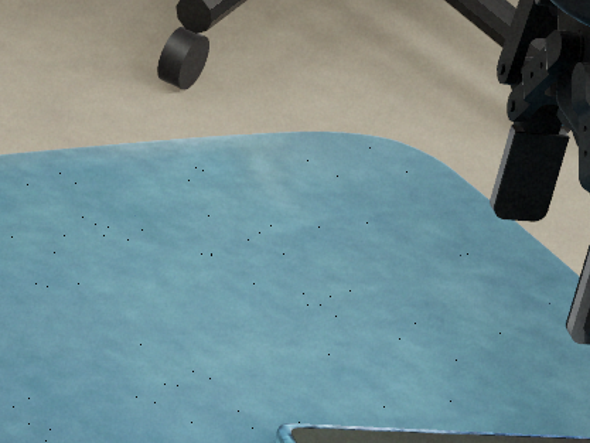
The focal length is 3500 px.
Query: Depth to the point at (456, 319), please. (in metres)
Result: 1.48
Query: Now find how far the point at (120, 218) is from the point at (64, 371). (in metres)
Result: 0.14
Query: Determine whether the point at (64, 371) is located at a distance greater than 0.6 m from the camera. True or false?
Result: true
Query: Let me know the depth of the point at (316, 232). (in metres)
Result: 1.52
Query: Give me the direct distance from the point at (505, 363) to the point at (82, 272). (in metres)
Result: 0.18
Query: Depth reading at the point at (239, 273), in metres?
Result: 1.47
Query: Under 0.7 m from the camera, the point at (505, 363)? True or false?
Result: false
